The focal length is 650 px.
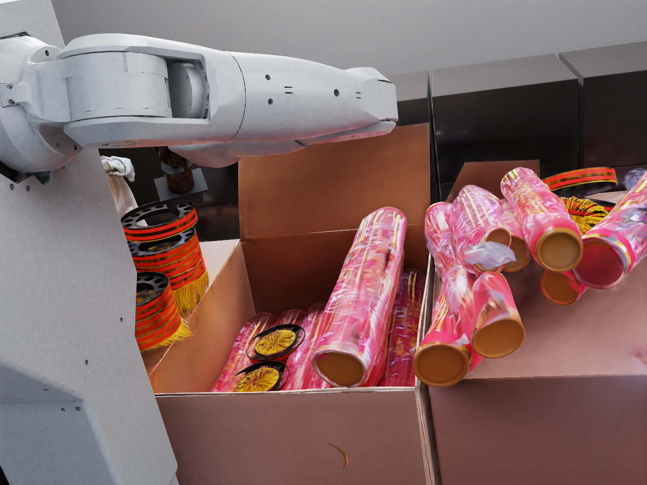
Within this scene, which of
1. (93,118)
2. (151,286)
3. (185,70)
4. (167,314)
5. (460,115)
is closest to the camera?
(93,118)

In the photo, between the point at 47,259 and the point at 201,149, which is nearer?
the point at 47,259

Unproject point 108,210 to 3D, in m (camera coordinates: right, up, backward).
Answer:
(-0.311, 0.047, -0.937)

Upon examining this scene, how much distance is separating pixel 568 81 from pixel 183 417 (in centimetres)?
215.2

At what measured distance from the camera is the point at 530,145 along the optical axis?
9.112 feet

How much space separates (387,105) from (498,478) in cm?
69.7

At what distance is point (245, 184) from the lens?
186.9 cm

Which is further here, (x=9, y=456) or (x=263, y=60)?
(x=9, y=456)

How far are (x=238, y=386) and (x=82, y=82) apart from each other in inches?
39.47

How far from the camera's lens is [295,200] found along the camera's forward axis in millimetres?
1820

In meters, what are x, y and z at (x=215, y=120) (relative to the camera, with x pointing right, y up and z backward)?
(-0.128, 0.144, -0.766)

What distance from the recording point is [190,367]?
1.44m

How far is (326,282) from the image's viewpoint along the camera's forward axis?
6.028ft

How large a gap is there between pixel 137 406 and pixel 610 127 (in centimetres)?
238.2

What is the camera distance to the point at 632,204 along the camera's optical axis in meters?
1.33

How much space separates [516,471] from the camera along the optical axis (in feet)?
3.80

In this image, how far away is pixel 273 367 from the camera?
1597mm
